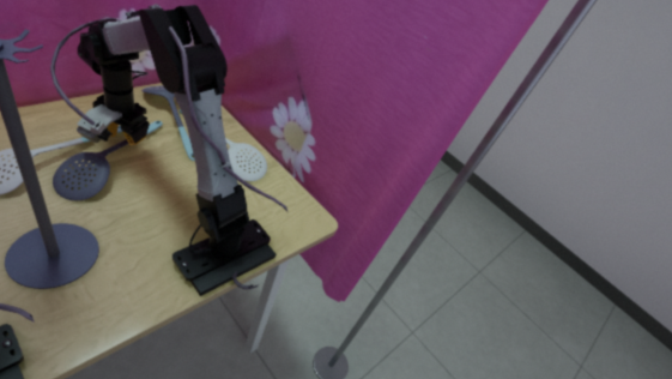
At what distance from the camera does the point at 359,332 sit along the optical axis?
1623mm

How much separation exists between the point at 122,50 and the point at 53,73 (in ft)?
0.535

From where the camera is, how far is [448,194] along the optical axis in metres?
0.855

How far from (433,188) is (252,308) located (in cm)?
140.2

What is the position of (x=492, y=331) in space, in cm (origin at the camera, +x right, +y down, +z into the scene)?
(73.1, 66.3, 182.8)

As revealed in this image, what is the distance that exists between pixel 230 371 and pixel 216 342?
0.118 meters

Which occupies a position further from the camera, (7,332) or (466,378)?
(466,378)

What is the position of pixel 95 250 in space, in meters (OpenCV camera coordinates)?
(-0.466, 0.118, 0.752)

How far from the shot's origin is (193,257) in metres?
0.782

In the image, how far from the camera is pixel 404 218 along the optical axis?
2.201m

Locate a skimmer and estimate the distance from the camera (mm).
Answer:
(104,175), 840 mm

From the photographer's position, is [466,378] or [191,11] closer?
[191,11]

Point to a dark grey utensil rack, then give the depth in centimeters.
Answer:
(37, 268), 69.6 centimeters

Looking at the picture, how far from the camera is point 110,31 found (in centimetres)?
70.2

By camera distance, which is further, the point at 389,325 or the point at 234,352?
the point at 389,325

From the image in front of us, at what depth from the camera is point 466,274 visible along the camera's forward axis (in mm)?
2040

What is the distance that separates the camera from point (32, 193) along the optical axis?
60.7 cm

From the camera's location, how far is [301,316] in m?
1.599

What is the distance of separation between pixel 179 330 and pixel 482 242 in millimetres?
1648
